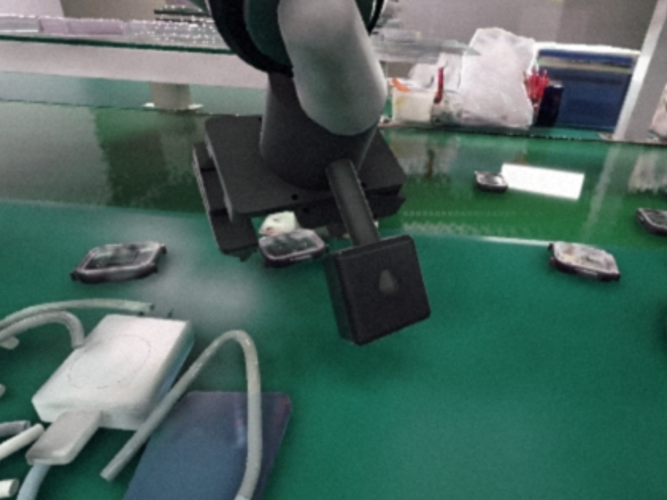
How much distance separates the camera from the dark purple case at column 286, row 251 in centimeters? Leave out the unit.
29.3
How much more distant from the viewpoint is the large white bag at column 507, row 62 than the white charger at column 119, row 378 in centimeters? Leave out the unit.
45.3
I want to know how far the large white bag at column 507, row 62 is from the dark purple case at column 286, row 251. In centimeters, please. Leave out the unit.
62.0
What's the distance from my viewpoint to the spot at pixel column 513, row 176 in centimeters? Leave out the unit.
46.2
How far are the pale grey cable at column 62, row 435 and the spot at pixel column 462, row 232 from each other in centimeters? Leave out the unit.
29.4
